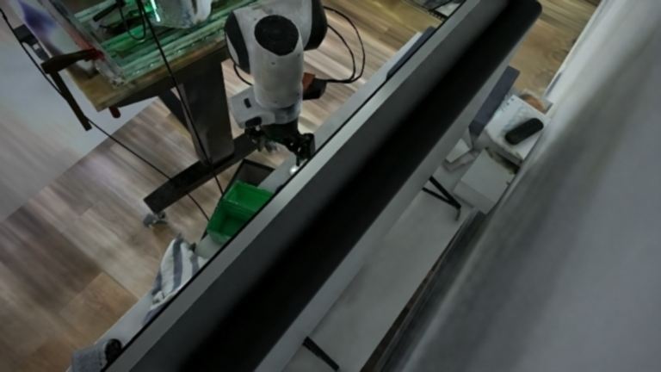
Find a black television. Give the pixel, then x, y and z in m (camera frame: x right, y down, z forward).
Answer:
[245, 302], at (-0.091, 0.126, 0.478)

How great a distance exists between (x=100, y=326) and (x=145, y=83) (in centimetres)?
87.3

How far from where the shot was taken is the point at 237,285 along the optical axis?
41.7 centimetres

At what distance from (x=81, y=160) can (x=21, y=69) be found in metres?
0.596

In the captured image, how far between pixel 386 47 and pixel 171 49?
136.5 cm

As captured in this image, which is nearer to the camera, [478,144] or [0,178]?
[478,144]

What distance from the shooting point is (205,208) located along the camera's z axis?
171.5 centimetres

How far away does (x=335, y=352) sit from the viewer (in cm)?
91.3

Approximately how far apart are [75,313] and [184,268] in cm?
80.4

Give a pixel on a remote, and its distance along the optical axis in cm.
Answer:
(519, 135), 109.7 cm

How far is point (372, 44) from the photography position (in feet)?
7.319

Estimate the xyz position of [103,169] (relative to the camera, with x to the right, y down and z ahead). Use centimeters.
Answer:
(-90.3, -6.7, 176.2)

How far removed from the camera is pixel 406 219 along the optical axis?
3.538 feet

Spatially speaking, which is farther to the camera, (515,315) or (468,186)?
(468,186)

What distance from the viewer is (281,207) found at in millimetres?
384

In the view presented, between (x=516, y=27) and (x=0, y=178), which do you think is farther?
(x=0, y=178)

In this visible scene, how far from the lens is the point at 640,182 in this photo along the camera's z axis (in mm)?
343

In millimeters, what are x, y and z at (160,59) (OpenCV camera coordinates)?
(-424, -314, 1103)

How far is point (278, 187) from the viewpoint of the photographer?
3.540 feet
